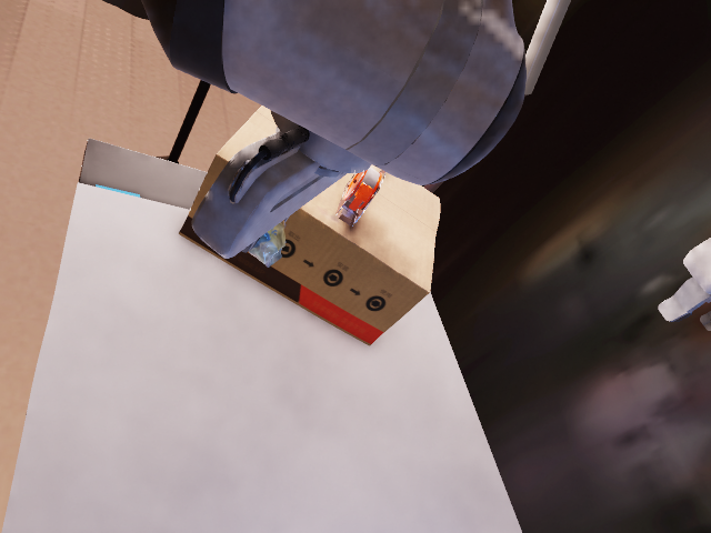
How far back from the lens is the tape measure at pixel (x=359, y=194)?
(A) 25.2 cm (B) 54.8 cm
(B)
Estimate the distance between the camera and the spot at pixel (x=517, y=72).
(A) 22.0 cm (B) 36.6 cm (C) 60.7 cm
(A)
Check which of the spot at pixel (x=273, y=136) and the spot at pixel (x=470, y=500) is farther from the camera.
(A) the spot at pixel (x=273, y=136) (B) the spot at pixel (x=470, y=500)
(B)
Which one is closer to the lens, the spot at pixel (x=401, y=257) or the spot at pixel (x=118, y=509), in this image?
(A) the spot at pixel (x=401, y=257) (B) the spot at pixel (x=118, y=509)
(B)
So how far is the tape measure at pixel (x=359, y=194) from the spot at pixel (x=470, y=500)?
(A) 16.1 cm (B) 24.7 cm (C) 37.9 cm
(C)
